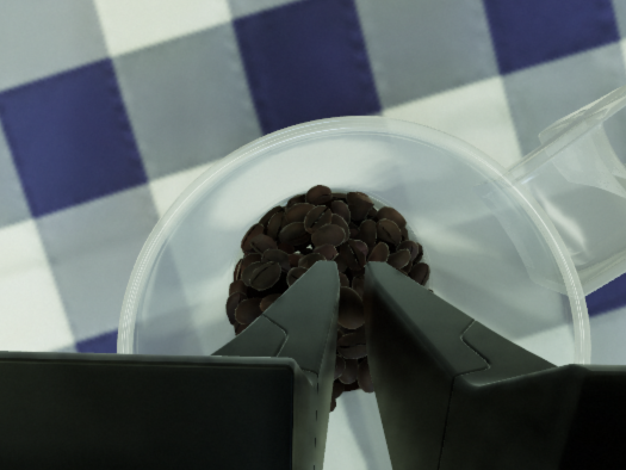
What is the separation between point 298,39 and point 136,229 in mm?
83

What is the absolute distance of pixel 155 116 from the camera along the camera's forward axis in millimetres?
172

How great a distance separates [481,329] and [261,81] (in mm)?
124

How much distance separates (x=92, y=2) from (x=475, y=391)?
0.565ft

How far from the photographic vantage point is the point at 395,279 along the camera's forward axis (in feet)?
0.32

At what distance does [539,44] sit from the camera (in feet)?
0.57

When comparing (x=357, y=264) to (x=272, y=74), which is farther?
(x=272, y=74)

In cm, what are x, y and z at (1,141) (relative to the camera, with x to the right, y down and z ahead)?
(-10.3, -3.1, 17.2)

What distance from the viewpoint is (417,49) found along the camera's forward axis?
6.79 inches

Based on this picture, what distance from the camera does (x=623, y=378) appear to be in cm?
3.8

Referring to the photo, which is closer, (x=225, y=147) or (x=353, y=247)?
(x=353, y=247)

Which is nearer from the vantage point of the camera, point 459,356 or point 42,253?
point 459,356

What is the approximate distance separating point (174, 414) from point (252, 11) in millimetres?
159

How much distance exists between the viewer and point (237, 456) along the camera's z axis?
40 mm

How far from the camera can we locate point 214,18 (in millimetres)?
171

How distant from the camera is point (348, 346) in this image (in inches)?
5.71

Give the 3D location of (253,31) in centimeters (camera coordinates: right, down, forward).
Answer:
(-2.0, -6.7, 17.1)

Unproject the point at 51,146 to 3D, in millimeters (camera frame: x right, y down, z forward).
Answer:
(-87, -30, 172)

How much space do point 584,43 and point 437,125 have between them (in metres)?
0.06

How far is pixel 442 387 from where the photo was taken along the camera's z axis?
65 mm

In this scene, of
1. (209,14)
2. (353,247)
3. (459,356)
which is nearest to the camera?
(459,356)

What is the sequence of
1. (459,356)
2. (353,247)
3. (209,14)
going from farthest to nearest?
(209,14)
(353,247)
(459,356)

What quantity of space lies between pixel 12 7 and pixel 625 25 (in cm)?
20.3
